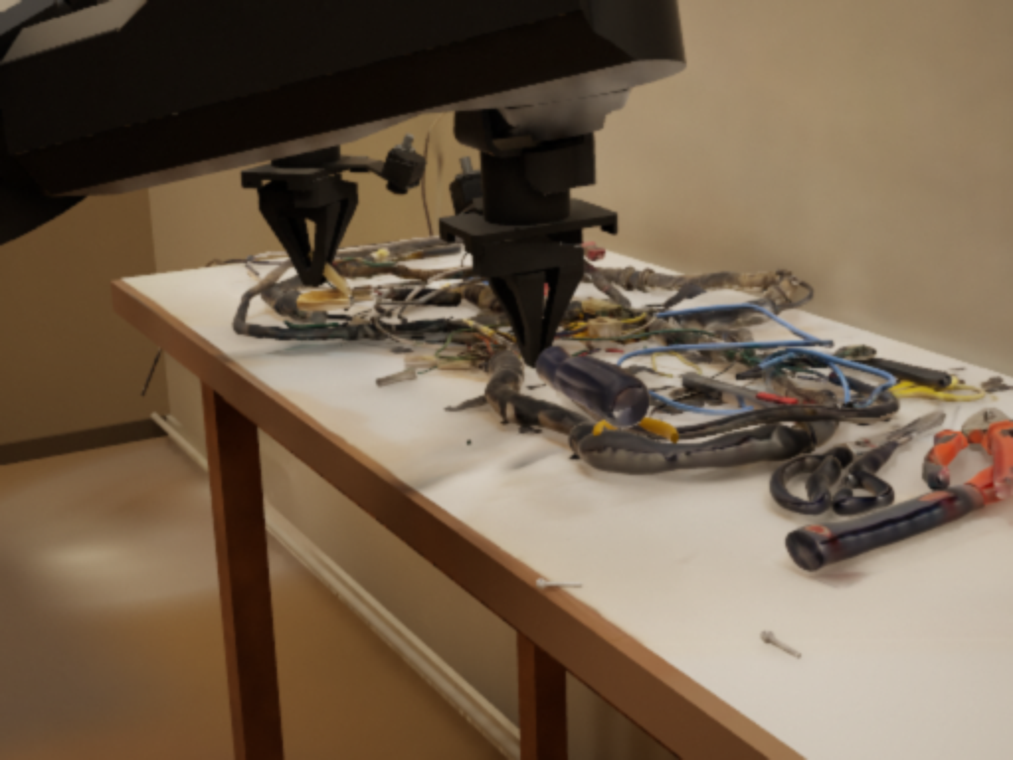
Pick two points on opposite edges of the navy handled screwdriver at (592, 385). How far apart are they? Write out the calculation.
Real size ≈ 2.9 cm
Endpoints: (581, 403), (607, 362)
Size in the image = √((607 - 581)² + (403 - 362)²) = 49 px
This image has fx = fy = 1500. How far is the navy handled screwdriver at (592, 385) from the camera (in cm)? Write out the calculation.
Distance from the camera = focal length × real size / size in the image = 1500 × 2.9 / 49 = 88.8 cm
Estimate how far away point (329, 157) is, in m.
1.202
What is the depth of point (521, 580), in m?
0.853
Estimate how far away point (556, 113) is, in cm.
73.3
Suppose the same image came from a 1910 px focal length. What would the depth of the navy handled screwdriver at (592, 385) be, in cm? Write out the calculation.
Distance from the camera = focal length × real size / size in the image = 1910 × 2.9 / 49 = 113.0 cm
